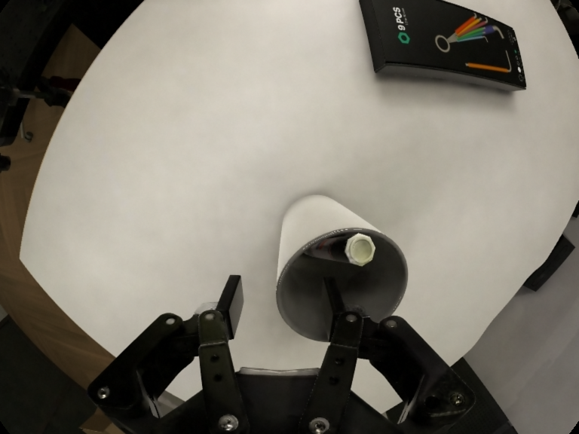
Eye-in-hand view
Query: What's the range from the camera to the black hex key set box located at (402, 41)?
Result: 178 mm.
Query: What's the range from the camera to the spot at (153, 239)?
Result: 255 mm.
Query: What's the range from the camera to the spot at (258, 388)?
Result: 69 mm.
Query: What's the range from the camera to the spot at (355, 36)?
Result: 204 mm.
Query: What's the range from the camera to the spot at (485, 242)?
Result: 286 mm.
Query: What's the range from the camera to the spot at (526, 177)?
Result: 260 mm.
